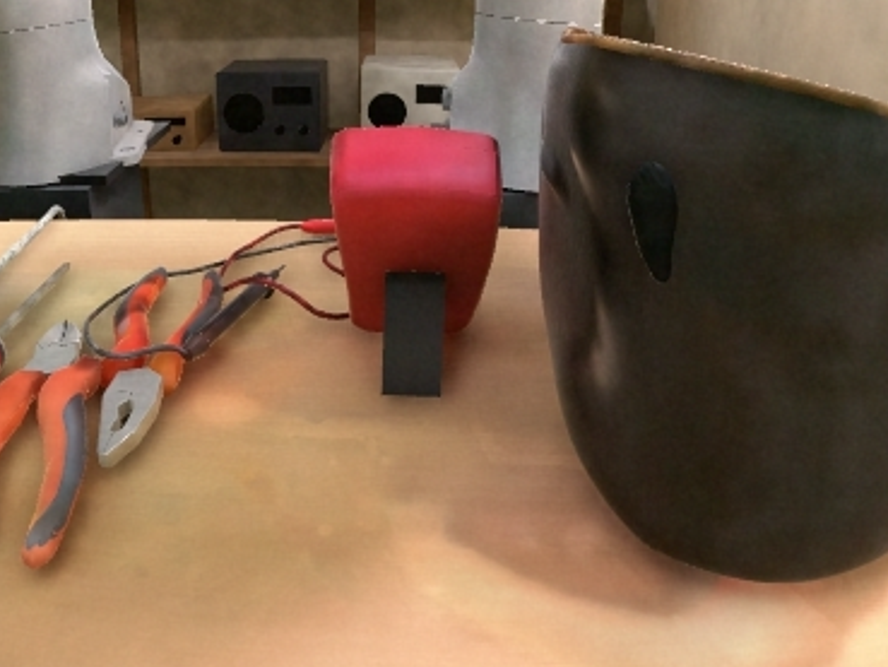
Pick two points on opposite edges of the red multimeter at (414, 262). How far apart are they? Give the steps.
Real size ≈ 6.6 cm
Edges: (342, 262), (492, 262)
Size in the image = 492 - 342 = 150 px
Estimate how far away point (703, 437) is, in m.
0.216
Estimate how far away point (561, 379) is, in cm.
27.4
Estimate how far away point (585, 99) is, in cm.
22.0
